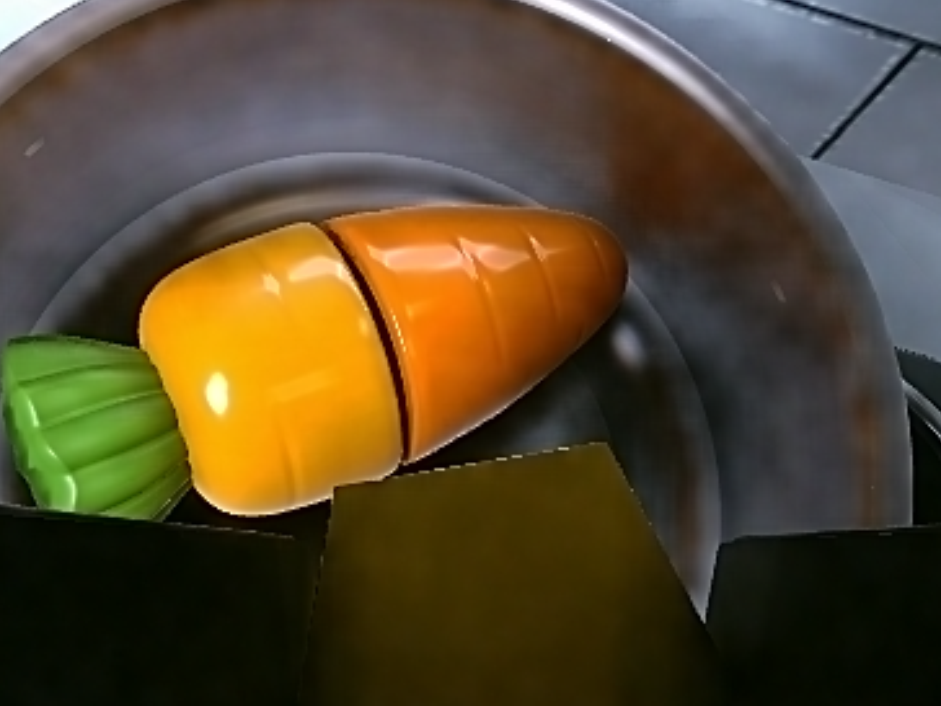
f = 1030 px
**Project the fingertip-to-toy carrot near (531,288) vector onto the approach axis: how long is it? Round it. Tell me briefly.**
That'd be 0.05 metres.

